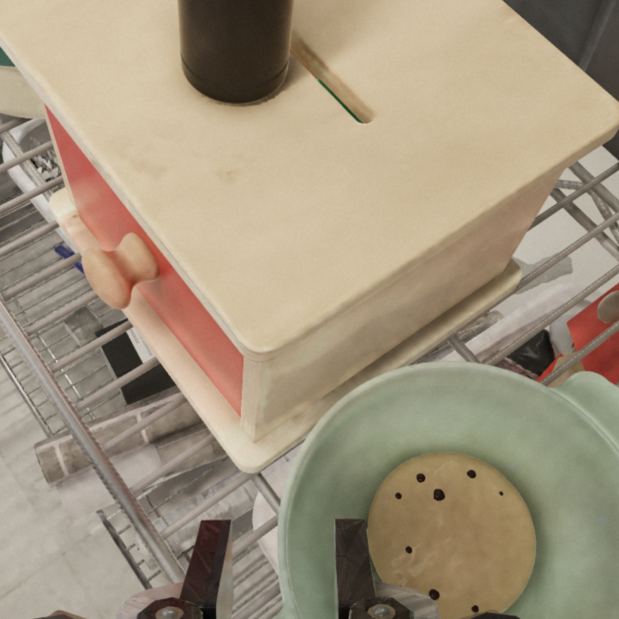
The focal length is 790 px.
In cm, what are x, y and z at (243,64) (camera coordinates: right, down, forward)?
(-1.9, -6.9, 22.3)

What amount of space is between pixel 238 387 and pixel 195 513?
53 millimetres

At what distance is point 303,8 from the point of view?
0.855 ft

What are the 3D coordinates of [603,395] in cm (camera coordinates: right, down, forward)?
(10.0, 2.9, 26.7)

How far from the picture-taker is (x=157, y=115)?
9.19 inches

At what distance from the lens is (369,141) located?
0.237m

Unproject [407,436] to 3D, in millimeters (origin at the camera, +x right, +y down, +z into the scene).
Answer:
(37, 48, 294)

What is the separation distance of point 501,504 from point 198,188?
15.5 centimetres

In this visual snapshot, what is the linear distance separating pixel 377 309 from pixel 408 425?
5.4 centimetres

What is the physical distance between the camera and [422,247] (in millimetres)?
221

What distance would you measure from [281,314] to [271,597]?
0.403ft

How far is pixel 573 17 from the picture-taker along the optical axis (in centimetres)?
36.2

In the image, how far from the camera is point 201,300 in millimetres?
213

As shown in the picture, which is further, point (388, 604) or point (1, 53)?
point (1, 53)

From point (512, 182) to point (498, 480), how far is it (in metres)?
0.114

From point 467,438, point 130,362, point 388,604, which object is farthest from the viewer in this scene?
point 130,362

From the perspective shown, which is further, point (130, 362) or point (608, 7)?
point (130, 362)

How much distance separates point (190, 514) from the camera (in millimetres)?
288

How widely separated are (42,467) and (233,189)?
0.684 meters

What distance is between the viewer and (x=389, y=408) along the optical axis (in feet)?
0.925

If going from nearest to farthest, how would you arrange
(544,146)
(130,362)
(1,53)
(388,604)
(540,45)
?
(388,604)
(544,146)
(540,45)
(1,53)
(130,362)

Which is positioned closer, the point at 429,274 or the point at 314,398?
the point at 429,274

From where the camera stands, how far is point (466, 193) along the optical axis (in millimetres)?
231
